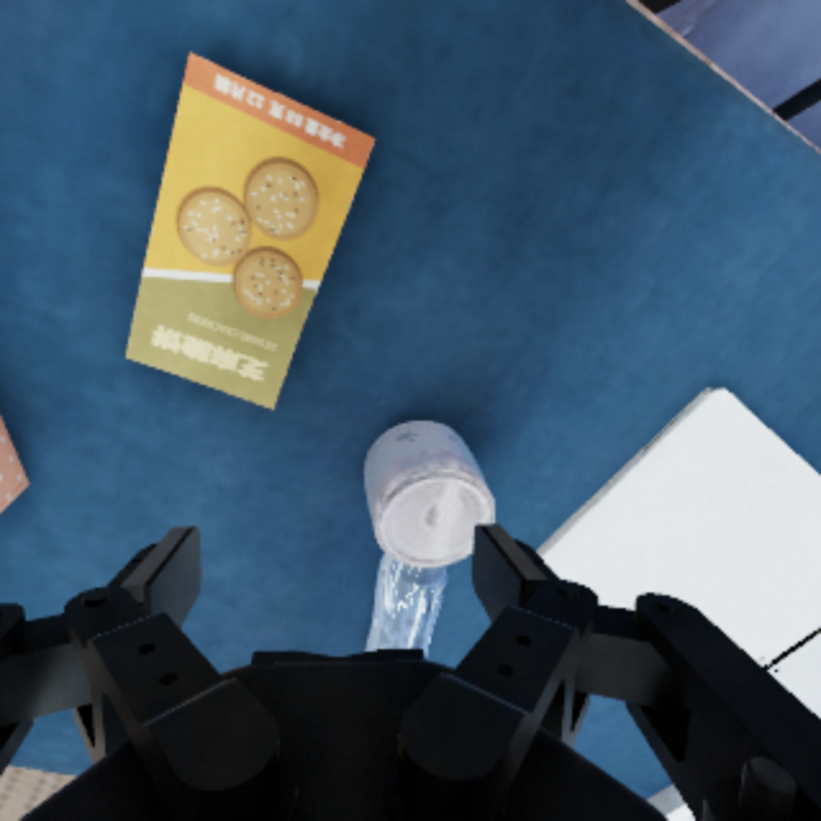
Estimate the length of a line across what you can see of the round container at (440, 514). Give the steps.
Physical size ≈ 7.0 cm
Edges: (372, 514), (495, 514)
Size in the image = 495 - 372 = 123 px
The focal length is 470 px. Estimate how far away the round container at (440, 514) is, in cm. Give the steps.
Depth = focal length * physical size / size in the image = 470 * 7.0 / 123 = 26.7 cm
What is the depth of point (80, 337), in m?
0.271
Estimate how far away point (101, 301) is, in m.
0.263
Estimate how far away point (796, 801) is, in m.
0.058
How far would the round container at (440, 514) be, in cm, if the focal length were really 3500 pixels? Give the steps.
Depth = focal length * physical size / size in the image = 3500 * 7.0 / 123 = 199.2 cm
